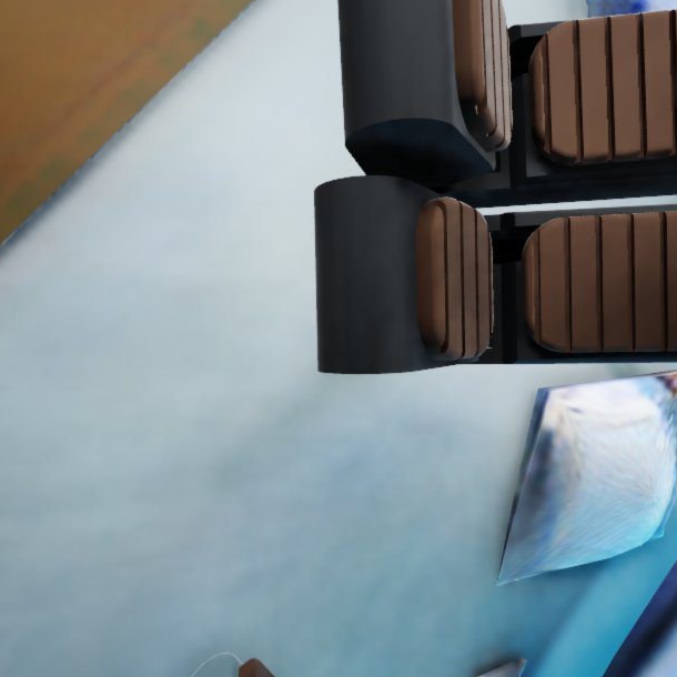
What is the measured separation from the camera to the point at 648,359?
67 millimetres

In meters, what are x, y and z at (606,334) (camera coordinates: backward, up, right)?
(-0.065, 0.001, 0.034)

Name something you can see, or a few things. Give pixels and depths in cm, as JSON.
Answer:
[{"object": "tiny scrap", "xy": [513, 670], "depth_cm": 15.1}, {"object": "small crumpled paper", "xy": [615, 478], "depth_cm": 13.7}]

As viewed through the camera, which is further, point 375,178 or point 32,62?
point 32,62

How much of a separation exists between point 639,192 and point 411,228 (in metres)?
0.046

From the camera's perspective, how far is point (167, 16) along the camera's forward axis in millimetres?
113

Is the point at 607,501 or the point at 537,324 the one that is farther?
the point at 607,501

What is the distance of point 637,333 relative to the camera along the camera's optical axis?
2.53 inches

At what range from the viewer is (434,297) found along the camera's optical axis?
0.051m

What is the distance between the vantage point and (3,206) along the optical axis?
105 mm

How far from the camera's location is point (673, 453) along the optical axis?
0.148m

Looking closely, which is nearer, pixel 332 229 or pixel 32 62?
pixel 332 229

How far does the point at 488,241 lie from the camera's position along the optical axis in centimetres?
6.3

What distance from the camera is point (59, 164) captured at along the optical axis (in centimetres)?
10.8

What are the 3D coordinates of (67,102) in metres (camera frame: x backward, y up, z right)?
(-0.108, 0.050, -0.058)

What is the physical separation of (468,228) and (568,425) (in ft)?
0.348

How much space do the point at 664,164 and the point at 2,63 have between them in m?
0.122
